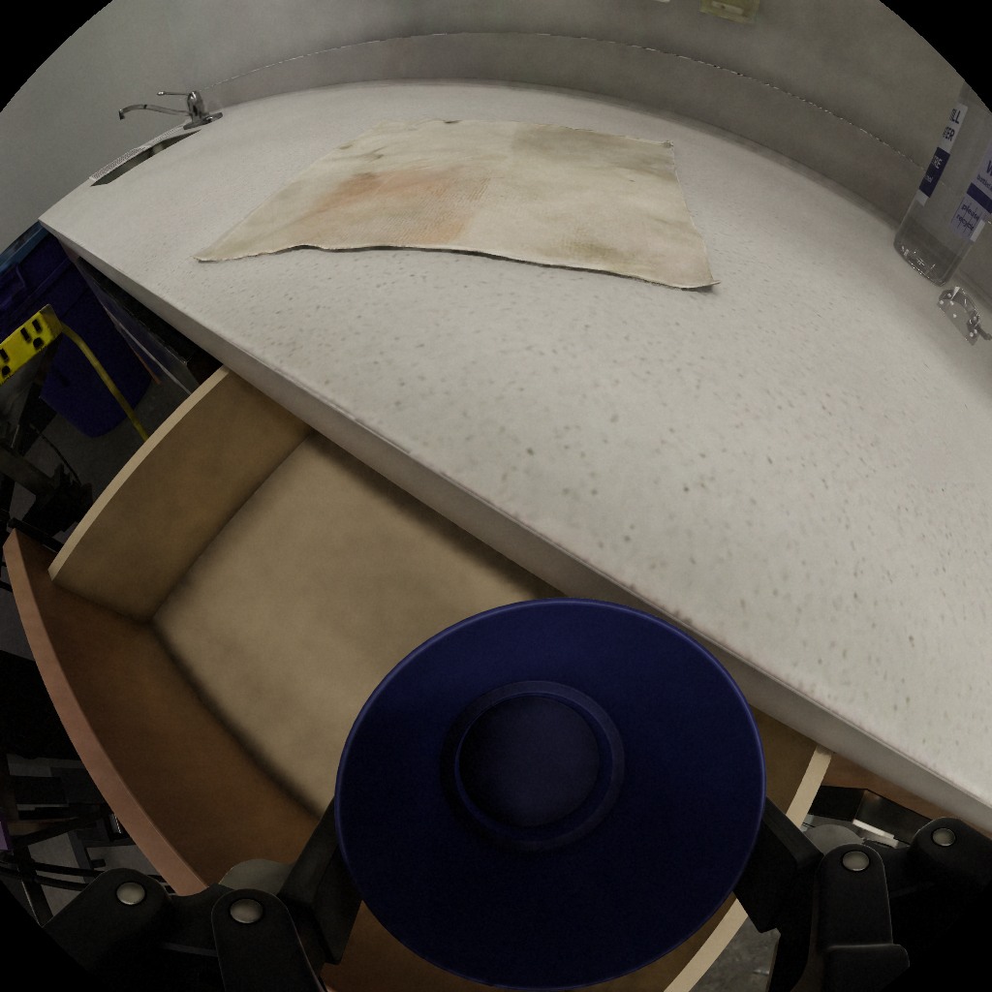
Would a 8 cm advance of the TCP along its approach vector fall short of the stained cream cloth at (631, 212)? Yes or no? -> Yes.
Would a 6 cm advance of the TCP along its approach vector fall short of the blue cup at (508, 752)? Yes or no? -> No.
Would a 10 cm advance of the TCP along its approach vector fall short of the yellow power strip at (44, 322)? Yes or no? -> No.
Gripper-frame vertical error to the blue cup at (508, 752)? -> 1.0 cm down.
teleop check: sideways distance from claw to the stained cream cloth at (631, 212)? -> 6.7 cm to the right.
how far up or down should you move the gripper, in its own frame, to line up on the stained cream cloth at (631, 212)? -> 23.8 cm up.
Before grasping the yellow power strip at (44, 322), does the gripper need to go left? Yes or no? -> Yes.
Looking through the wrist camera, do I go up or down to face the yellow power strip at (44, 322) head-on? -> Up.
